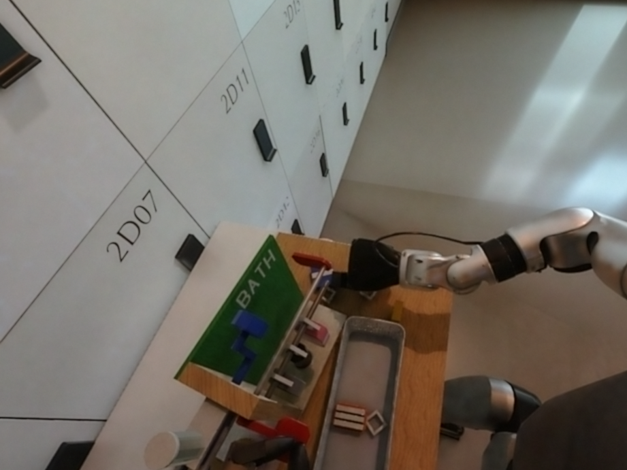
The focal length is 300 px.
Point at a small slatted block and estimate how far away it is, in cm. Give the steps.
Position in the image: (348, 416)
Edges: (333, 414), (387, 425)
Apparent size = √((387 - 333)² + (425 - 414)²) = 55 px
Real size ≈ 8.2 cm
Distance from the camera = focal length × real size / apparent size = 300 × 8.2 / 55 = 44.7 cm
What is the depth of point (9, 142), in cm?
32.2
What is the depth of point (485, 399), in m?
0.538
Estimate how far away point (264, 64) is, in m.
0.762
